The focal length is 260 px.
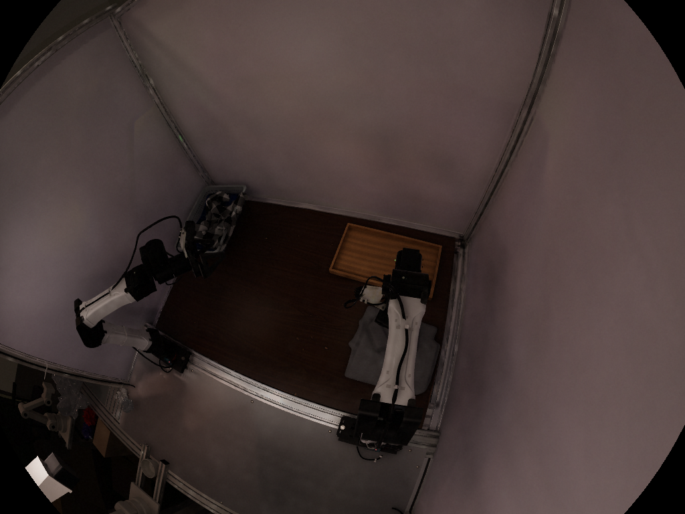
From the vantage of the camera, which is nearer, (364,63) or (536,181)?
(536,181)

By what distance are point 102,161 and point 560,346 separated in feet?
4.15

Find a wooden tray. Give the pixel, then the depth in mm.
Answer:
(361, 227), 995 mm

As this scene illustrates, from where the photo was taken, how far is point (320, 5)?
39.5 cm

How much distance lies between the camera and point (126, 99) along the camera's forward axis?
0.59 metres

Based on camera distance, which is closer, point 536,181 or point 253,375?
point 536,181

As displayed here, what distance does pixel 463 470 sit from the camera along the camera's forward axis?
0.40 meters

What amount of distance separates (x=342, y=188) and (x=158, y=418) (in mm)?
1180

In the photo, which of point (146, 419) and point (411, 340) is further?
point (146, 419)

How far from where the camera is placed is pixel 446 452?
54.3 centimetres

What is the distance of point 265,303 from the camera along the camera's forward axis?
91.4cm

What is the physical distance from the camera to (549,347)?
0.30m

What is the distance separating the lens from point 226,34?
0.48 meters

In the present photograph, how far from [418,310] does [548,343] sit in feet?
0.75

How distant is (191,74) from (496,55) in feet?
2.88

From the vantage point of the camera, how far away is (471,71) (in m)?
0.45

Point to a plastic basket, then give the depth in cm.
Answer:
[201, 198], 112.6 cm

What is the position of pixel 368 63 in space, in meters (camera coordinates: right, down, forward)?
(0.064, -0.467, 0.512)

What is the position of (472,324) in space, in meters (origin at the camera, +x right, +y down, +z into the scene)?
(0.399, 0.208, 0.721)
